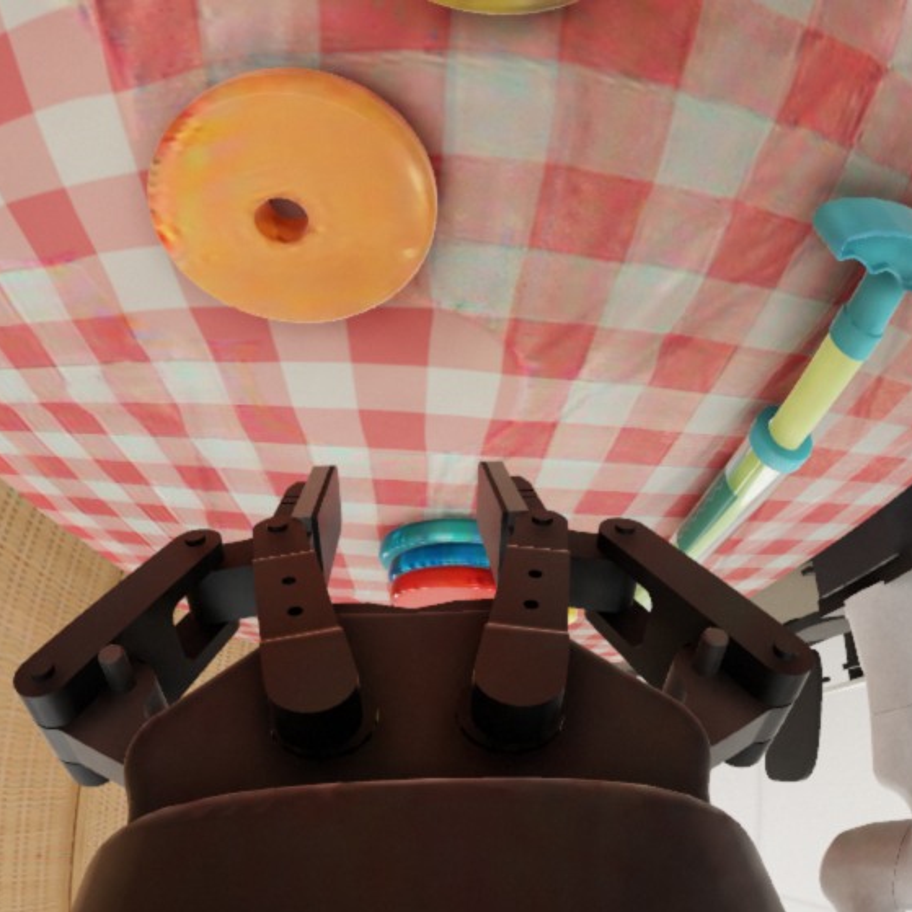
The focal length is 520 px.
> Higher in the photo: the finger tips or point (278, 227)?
point (278, 227)
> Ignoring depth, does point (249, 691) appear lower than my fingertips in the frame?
yes
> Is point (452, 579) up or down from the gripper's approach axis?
down
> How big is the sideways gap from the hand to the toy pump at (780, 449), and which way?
right by 16.5 cm
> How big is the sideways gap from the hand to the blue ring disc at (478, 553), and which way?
right by 4.4 cm
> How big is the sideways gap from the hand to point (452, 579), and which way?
right by 2.8 cm
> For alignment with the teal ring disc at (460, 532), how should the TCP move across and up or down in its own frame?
right by 3.4 cm, then down by 8.7 cm
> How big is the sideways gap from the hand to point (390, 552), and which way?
left by 1.0 cm
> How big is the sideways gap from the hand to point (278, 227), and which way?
left by 3.9 cm
